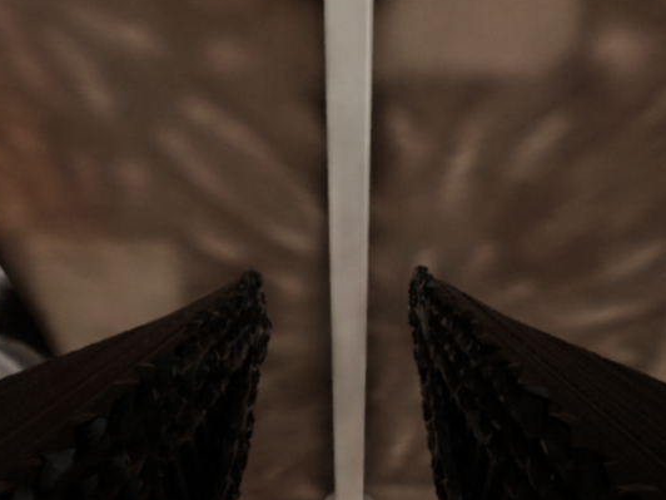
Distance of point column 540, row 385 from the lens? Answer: 4.0 cm.
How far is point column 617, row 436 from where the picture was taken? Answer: 3.3 cm.
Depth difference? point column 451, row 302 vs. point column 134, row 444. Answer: 2.5 cm.
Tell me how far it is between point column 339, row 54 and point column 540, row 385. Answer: 7.4 cm.
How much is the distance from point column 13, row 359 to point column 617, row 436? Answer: 15.9 cm.
